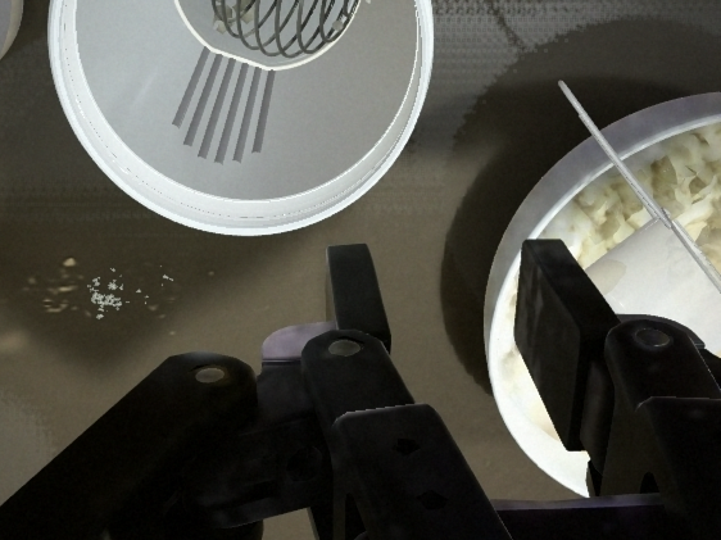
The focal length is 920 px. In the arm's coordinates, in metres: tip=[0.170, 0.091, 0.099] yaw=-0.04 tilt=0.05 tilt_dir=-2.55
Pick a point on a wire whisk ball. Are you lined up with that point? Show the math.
Wire whisk ball: at (299, 28)
Going straight down, the gripper lands at: (377, 48)
Gap right in the picture: about -0.029 m
Gap up in the picture: about 0.019 m
Picture right, in the arm's axes = (cos(yaw), sin(yaw)) = (cos(-0.04), sin(-0.04)) = (0.999, -0.040)
Picture up, in the arm's axes = (-sin(yaw), cos(yaw)) = (0.040, 0.999)
Move = gap right * picture right + gap up * picture up = -0.029 * (0.999, -0.040) + 0.019 * (0.040, 0.999) = (-0.028, 0.020) m
New position = tip + move = (0.170, 0.091) + (-0.028, 0.020) = (0.142, 0.111) m
Length of the move = sqrt((-0.028)^2 + 0.020^2) = 0.034 m
Lined up (within 0.02 m)? 0.034 >= 0.02, so no
